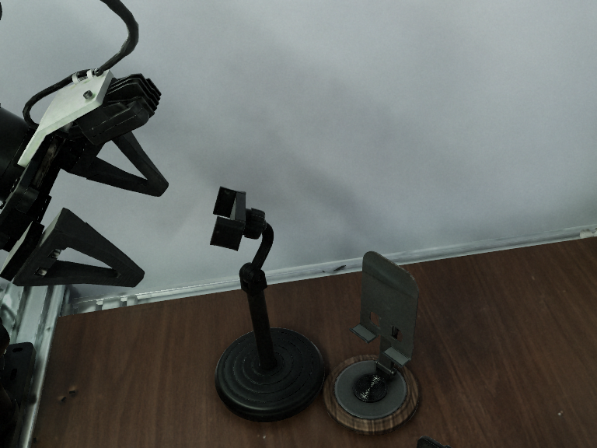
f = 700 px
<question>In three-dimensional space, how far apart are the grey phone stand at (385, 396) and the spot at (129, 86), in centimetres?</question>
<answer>40.7 centimeters</answer>
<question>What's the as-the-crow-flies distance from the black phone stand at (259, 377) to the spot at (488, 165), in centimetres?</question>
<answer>38.6 centimeters</answer>
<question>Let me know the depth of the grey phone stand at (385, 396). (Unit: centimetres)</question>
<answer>68.4 centimeters</answer>
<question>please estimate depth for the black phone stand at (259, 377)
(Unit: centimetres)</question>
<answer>70.4 centimeters</answer>
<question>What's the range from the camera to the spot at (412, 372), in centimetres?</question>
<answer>71.6 centimeters</answer>
